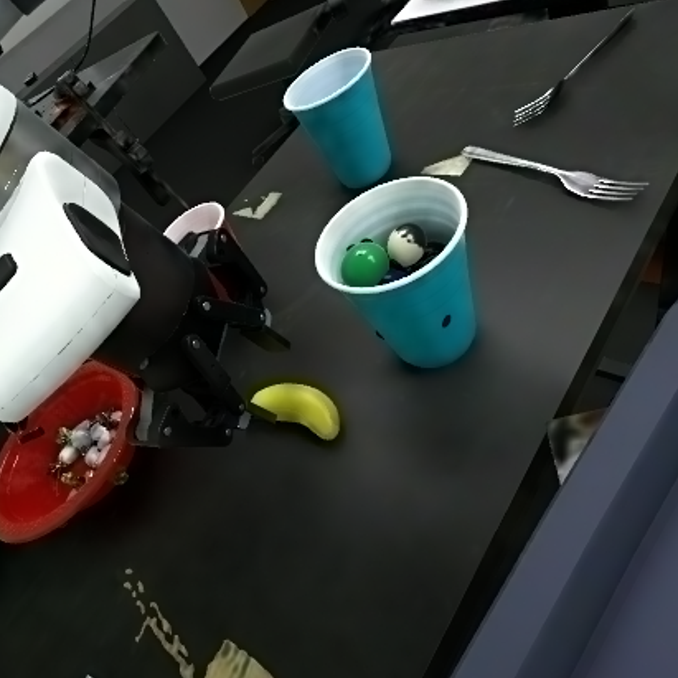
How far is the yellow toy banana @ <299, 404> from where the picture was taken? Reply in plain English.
The distance between the lens and the yellow toy banana @ <299, 404> is 348 millimeters.
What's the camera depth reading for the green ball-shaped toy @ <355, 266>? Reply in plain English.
Relative to the camera, the green ball-shaped toy @ <355, 266> sits at a depth of 300 millimeters.
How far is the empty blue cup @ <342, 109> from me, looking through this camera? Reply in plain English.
The empty blue cup @ <342, 109> sits 442 millimeters from the camera.
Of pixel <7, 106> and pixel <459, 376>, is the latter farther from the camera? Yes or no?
Yes.
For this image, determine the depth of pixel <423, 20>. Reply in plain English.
Pixel <423, 20> has a depth from the camera of 942 millimeters.
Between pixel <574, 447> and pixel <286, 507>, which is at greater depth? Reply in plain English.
Between pixel <574, 447> and pixel <286, 507>, the more distant from the lens is pixel <286, 507>.
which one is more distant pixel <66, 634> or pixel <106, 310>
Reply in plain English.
Looking at pixel <66, 634> and pixel <106, 310>, the one further back is pixel <66, 634>.
